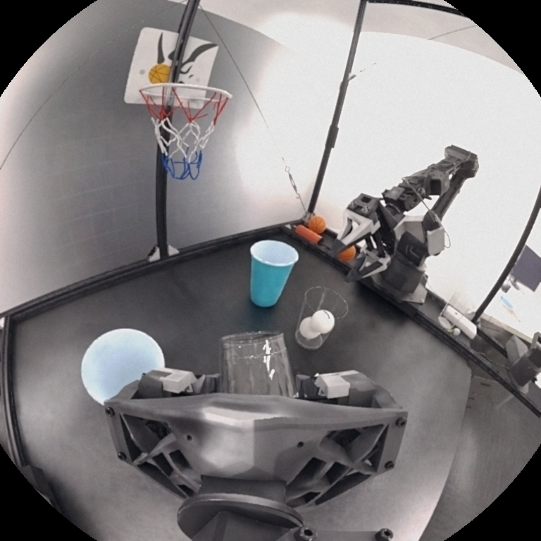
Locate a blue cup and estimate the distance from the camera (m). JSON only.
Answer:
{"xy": [268, 275], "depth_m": 0.388}

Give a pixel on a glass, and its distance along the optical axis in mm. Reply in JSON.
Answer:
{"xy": [308, 328], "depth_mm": 351}

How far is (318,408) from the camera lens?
0.245 ft

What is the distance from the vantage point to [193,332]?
0.36 m

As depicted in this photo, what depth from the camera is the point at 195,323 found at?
1.240ft

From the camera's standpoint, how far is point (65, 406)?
0.18m

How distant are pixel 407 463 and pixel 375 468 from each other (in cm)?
29.0

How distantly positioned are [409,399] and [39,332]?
28.03 inches

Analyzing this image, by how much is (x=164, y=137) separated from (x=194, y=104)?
0.288 feet

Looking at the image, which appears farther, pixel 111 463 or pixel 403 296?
pixel 403 296

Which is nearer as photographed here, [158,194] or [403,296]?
[158,194]

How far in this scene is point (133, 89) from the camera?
0.23m

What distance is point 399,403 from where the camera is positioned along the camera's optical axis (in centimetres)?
30.0

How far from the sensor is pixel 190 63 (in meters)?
0.26

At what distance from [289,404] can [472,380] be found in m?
1.53

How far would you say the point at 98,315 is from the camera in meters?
0.33

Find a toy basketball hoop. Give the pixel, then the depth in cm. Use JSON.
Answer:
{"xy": [191, 82], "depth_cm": 29.1}

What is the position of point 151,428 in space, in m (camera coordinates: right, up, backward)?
(-0.063, -0.083, -0.084)

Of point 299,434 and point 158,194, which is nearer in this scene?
point 299,434

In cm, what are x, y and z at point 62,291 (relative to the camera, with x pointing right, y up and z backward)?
(-43.1, -4.5, -31.4)
